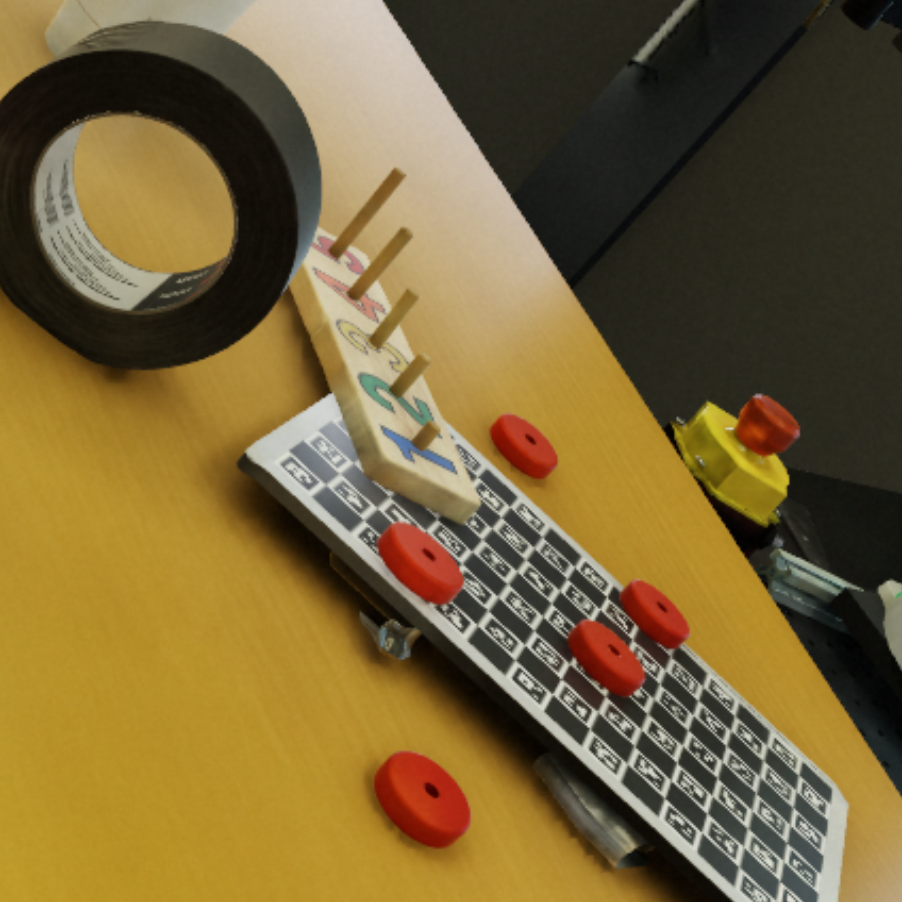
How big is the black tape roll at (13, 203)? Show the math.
Actual span ≈ 13.1 cm
Opposite edges: (5, 295), (294, 98)
Span in the image = √((294 − 5)² + (295 − 98)²) = 350 px
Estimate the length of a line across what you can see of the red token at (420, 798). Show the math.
Actual span ≈ 3.7 cm
Opposite edges: (384, 761), (460, 838)
Span in the image = √((460 − 384)² + (838 − 761)²) = 108 px
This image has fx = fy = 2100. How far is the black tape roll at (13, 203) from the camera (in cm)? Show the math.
Depth = focal length × actual span / span in the image = 2100 × 13.1 / 350 = 78.6 cm
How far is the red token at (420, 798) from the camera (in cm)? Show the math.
Depth = focal length × actual span / span in the image = 2100 × 3.7 / 108 = 71.9 cm
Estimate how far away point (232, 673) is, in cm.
71.3
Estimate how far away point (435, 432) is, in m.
0.874
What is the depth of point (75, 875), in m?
0.586
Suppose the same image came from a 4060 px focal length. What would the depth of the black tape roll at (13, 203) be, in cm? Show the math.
Depth = focal length × actual span / span in the image = 4060 × 13.1 / 350 = 152.0 cm
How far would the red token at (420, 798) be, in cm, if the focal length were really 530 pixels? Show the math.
Depth = focal length × actual span / span in the image = 530 × 3.7 / 108 = 18.2 cm
